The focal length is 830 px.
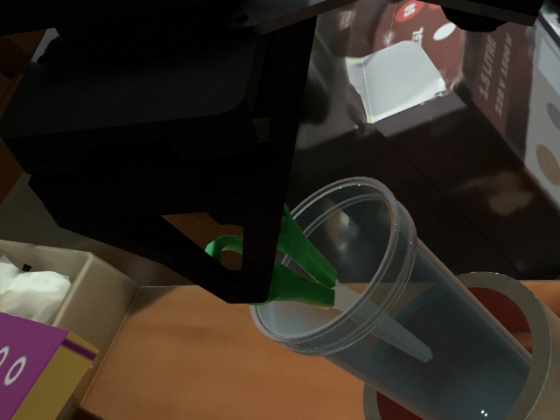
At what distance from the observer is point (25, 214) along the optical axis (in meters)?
0.919

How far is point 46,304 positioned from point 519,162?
1.357 ft

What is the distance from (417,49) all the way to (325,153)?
0.109m

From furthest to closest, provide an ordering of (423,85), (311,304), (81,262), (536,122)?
(81,262)
(536,122)
(423,85)
(311,304)

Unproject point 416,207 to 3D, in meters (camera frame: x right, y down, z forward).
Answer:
(0.113, -0.002, 0.683)

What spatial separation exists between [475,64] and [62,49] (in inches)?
17.27

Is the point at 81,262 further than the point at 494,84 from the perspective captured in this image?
Yes

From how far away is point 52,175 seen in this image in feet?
0.707

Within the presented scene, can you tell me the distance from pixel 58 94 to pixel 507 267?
0.578 meters

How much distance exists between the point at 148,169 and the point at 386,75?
43.0 centimetres

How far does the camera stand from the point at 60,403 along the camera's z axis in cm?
55.5

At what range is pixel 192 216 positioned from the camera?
0.857 meters

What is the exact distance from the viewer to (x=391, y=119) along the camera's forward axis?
61.1 centimetres

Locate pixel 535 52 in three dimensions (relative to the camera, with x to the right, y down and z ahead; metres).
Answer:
(0.212, -0.130, 0.686)

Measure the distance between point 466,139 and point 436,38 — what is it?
82 mm

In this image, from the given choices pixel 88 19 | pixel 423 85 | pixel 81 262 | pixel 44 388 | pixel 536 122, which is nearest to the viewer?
pixel 88 19

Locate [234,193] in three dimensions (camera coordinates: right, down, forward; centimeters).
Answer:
(-1.2, -0.4, 20.9)

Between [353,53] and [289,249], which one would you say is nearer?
[289,249]

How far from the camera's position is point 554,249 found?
69.1cm

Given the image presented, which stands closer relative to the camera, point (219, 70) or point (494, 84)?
point (219, 70)

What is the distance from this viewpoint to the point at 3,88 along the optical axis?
2105mm

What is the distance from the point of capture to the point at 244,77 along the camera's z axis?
192 mm

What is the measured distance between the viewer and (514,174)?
628 millimetres
